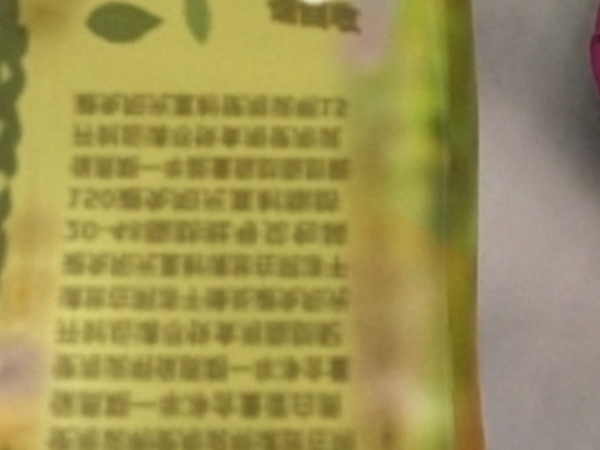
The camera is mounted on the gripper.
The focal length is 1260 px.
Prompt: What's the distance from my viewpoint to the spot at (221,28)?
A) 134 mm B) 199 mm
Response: A)

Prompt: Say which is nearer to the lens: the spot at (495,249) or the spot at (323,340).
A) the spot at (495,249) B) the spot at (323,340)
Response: B)

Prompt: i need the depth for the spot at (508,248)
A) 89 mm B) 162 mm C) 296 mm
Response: C)

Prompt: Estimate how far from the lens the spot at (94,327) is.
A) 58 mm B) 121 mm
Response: B)

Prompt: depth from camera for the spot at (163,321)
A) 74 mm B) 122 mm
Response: B)

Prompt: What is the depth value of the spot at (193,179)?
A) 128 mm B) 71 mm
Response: A)

